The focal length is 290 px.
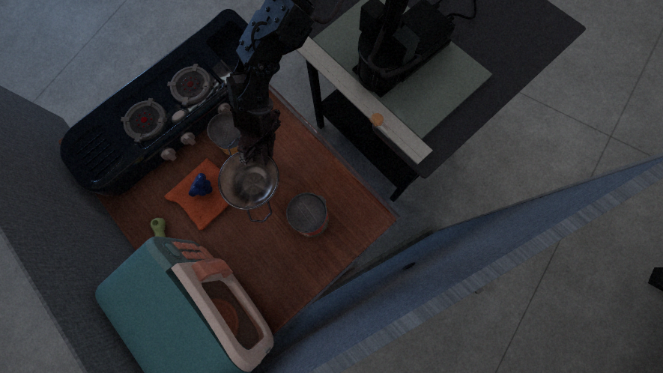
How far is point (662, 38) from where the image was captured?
138.8cm

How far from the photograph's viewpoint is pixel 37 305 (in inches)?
45.50

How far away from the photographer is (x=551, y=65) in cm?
137.1

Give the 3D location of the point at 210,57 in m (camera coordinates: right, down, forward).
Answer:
(-0.245, -0.258, 0.579)

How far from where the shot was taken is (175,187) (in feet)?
1.799

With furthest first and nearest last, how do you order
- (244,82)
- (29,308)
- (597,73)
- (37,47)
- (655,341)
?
(37,47) > (597,73) > (29,308) > (655,341) > (244,82)

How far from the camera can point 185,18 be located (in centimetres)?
151.5

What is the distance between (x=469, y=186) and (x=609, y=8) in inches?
45.21

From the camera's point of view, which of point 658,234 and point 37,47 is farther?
point 37,47

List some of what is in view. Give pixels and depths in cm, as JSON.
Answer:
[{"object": "black toy stove", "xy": [179, 91], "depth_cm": 56.0}, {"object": "tomato can", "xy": [303, 210], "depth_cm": 46.1}, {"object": "silver pot", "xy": [250, 179], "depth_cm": 47.3}]

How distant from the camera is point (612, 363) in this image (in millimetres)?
1043

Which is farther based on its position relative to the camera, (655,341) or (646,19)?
(646,19)

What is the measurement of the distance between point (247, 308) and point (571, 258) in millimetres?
1284

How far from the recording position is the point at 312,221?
0.456 metres

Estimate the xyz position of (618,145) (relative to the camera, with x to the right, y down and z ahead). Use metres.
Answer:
(1.222, -0.171, 1.260)

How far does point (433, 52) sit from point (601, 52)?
134.6 cm

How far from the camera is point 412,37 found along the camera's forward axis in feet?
1.528

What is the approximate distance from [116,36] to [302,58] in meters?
0.995
